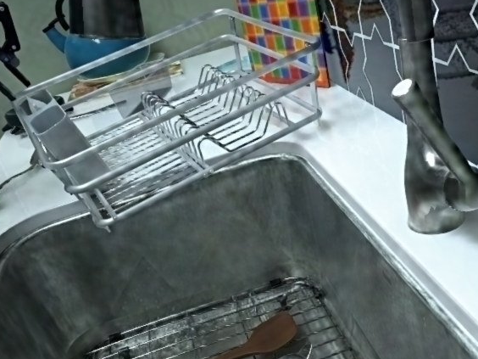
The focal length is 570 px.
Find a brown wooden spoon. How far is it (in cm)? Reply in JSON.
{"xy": [271, 333], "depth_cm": 78.0}
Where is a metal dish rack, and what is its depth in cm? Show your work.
Pixel: (193, 102)
Edges: (49, 169), (321, 42)
Size in pixels = √((321 − 49)² + (169 − 42)²) = 300 px
Physical size ≈ 36.5 cm
Depth = focal length × physical size / size in pixels = 570 × 36.5 / 300 = 69.3 cm
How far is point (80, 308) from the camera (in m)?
0.838
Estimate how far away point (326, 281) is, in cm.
86.2
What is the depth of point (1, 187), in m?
0.881
